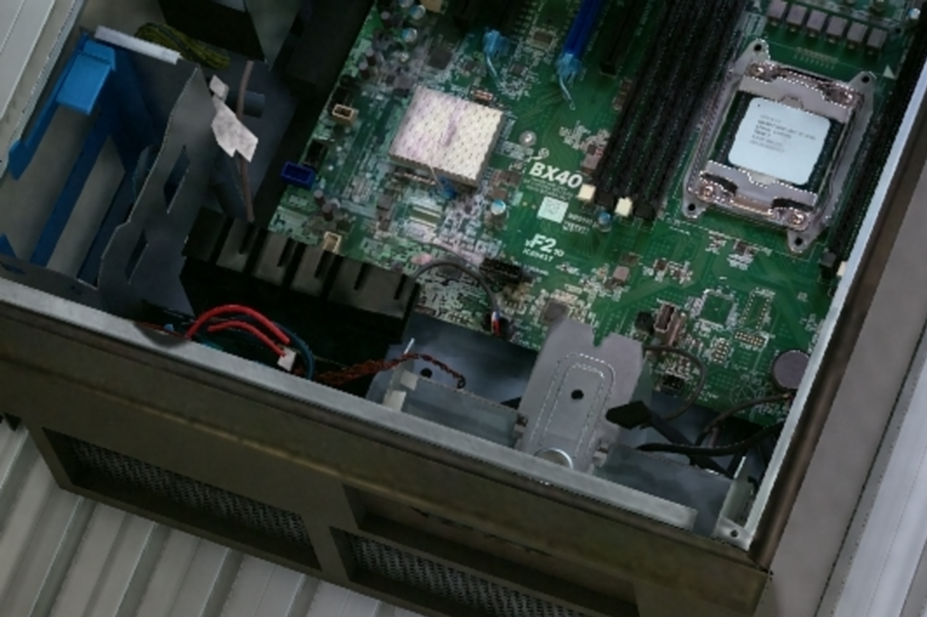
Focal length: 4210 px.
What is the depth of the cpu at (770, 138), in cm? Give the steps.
Physical span ≈ 4.5 cm
Edge pixels: (739, 125), (820, 159)
Span in pixels = √((820 - 739)² + (159 - 125)²) = 88 px
Depth = focal length · physical span / span in pixels = 4210 · 4.5 / 88 = 215.3 cm
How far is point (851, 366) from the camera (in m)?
1.894
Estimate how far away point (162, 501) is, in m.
2.057
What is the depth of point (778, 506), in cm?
186.0
